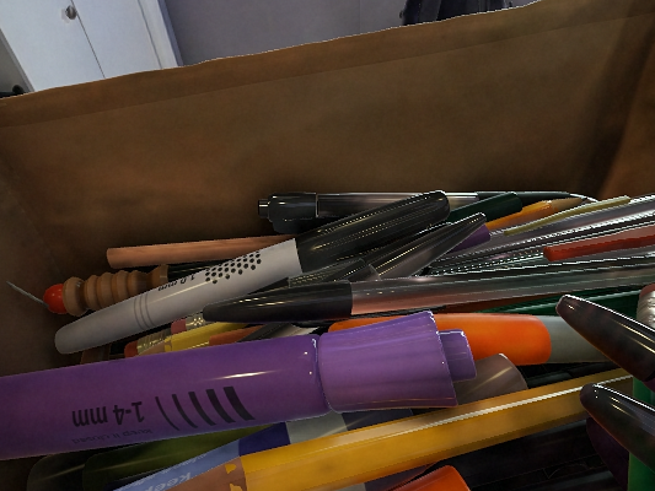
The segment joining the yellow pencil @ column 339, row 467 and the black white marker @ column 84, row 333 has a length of 10.0 cm.
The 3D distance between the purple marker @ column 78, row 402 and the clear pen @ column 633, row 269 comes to 13.7 cm.
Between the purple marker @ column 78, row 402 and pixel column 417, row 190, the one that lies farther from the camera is pixel column 417, row 190.
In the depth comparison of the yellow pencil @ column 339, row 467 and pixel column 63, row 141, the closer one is the yellow pencil @ column 339, row 467.
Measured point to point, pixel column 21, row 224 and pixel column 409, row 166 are 13.4 cm apart.
